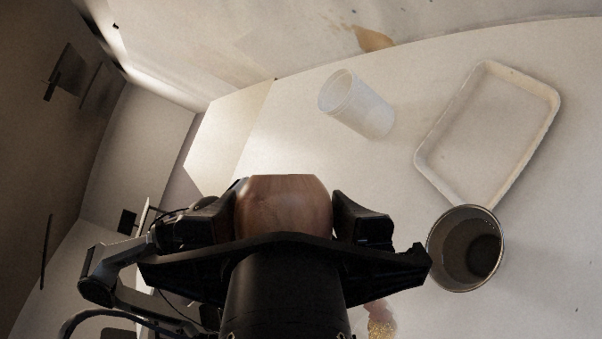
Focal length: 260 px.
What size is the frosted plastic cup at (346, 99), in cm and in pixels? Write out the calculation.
Physical span ≈ 16.6 cm
Opposite edges: (325, 80), (384, 135)
Apparent span = sqrt((384 - 325)^2 + (135 - 80)^2) = 81 px
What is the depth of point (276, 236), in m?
0.114
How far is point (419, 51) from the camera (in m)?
0.503
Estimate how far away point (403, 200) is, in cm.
41.7
